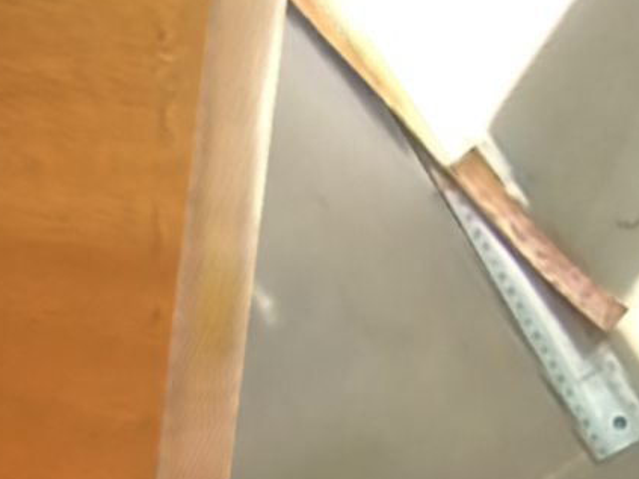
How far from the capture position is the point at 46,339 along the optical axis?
18.5cm

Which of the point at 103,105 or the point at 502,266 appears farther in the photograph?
the point at 502,266

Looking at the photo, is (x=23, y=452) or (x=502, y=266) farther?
(x=502, y=266)

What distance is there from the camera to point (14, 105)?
0.184m

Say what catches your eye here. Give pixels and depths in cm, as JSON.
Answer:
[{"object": "metal ruler", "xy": [565, 355], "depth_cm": 66.3}, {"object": "brown wooden strip", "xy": [473, 163], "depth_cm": 65.7}]

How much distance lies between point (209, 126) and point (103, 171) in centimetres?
1.9

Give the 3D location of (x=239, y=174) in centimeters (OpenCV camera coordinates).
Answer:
(-1.4, -1.1, 19.5)

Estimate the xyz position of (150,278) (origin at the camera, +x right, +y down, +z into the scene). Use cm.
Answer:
(-2.8, 0.6, 18.5)

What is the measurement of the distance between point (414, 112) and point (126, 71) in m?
0.484

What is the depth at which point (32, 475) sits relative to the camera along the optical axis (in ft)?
0.608

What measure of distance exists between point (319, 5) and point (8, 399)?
1.639 feet

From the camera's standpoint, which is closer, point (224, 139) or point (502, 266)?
point (224, 139)

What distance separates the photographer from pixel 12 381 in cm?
18.5

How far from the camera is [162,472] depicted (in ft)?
0.612

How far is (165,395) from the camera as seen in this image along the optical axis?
185mm

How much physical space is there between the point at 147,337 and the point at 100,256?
1.6cm

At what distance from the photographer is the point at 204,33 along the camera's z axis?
0.184 m

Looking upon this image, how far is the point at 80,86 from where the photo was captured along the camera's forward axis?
0.184 meters
